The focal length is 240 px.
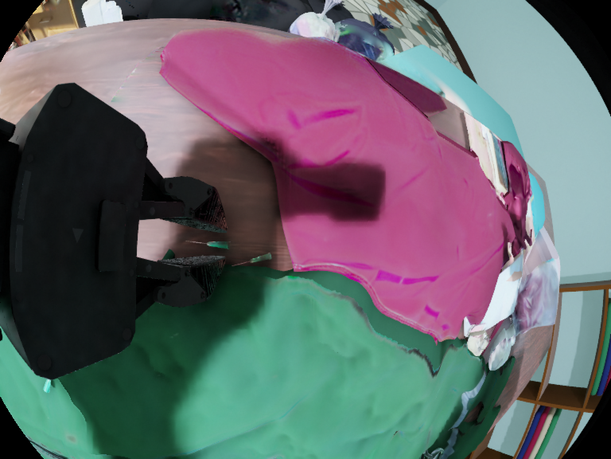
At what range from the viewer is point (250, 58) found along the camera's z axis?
0.198 meters

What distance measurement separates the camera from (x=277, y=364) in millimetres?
187

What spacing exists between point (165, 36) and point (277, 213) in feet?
0.914

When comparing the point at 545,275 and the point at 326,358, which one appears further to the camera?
the point at 545,275

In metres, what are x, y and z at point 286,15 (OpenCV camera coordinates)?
(-0.086, -0.983, 0.792)

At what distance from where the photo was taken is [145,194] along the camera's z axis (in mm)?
98

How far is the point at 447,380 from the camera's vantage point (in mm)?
253

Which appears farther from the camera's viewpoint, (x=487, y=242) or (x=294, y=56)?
(x=487, y=242)

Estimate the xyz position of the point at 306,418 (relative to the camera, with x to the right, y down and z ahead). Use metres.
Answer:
(0.001, 0.180, 0.179)

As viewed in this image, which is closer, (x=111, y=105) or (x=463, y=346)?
(x=111, y=105)

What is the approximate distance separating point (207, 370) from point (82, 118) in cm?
18.2

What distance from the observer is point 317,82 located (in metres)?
0.202

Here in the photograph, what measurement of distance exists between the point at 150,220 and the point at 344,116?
0.192 m

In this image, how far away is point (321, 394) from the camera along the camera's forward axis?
0.197 metres

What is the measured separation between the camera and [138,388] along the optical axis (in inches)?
5.21

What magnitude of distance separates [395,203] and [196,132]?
214 millimetres

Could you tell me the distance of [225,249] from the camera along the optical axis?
7.96 inches
